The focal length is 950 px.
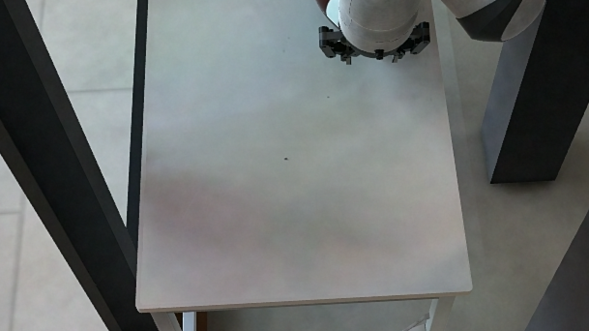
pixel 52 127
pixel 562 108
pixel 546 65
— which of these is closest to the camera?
pixel 52 127

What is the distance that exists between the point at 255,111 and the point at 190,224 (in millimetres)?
183

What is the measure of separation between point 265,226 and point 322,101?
0.656 feet

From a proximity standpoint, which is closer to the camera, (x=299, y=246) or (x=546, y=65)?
(x=299, y=246)

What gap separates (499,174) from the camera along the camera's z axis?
1993 mm

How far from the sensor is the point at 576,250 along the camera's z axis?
1.399 metres

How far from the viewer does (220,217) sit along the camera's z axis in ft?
3.926

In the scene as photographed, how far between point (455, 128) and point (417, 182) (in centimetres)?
91.8

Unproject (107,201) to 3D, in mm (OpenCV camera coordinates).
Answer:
(-270, 52, 1373)

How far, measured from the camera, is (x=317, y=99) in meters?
1.278

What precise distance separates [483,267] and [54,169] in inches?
39.98

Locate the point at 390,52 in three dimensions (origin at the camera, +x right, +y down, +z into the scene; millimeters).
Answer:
(113, -133, 1115)

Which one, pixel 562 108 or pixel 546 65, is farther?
pixel 562 108

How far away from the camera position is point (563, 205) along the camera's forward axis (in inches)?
78.73

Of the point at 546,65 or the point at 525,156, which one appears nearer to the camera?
the point at 546,65

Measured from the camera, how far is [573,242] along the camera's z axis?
1417 mm

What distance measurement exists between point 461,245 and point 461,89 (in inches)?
40.75

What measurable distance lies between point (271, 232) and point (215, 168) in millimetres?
118

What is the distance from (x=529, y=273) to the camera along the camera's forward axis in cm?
192.8

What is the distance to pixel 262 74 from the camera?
4.268 feet

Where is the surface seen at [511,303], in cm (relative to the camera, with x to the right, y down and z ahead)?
(43.5, 27.6, 189.9)

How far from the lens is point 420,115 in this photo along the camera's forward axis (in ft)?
4.133

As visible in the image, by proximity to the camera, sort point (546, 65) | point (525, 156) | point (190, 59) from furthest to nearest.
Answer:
point (525, 156) > point (546, 65) > point (190, 59)
